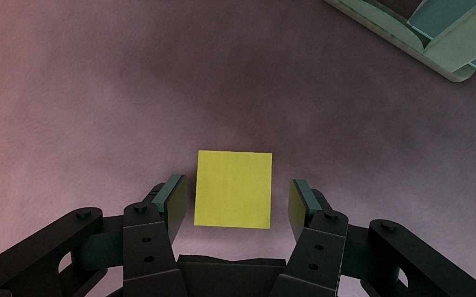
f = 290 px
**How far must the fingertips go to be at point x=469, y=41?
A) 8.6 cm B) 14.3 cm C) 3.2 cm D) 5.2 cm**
B

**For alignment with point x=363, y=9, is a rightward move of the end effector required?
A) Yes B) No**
A

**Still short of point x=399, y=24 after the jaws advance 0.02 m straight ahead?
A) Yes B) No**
A

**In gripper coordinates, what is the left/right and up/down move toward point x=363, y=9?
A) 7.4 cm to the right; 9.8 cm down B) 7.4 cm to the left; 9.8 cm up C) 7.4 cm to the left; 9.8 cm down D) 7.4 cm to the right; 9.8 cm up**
D

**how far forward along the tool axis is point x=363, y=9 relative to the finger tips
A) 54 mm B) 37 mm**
A

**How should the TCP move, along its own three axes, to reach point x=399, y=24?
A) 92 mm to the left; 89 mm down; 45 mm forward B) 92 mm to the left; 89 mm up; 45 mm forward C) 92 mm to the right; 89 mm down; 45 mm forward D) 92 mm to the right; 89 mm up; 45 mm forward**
D

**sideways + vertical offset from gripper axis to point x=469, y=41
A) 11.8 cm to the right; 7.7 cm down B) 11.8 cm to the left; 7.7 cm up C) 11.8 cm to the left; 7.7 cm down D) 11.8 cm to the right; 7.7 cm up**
D

